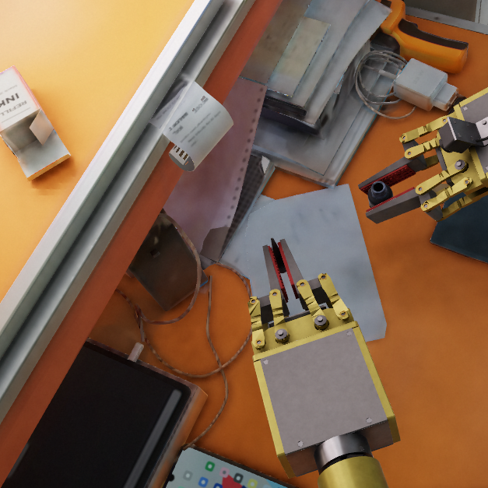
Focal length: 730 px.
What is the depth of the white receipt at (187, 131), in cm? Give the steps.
Physical size ~ 6.4 cm
Edge pixels: (168, 154), (216, 99)
Size in the image = sqrt((216 - 168)**2 + (154 - 99)**2) = 73 px
Distance from the camera = focal length * physical size / size in the image = 730 * 6.4 / 73 = 64.0 cm
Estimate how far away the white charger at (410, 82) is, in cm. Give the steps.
Physical size ~ 8.1 cm
Edge pixels: (400, 118), (418, 60)
Size in the image = sqrt((418 - 400)**2 + (118 - 60)**2) = 61 px
Distance from the camera = focal length * physical size / size in the image = 730 * 8.1 / 61 = 96.9 cm
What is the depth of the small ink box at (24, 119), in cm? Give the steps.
Physical size ~ 4.2 cm
Edge pixels: (0, 135), (42, 109)
Size in the image = sqrt((42 - 0)**2 + (135 - 109)**2) = 49 px
Distance from the camera = focal length * physical size / size in the image = 730 * 4.2 / 49 = 62.6 cm
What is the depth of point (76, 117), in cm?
64.7
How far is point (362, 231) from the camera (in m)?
0.895
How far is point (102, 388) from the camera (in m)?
0.801
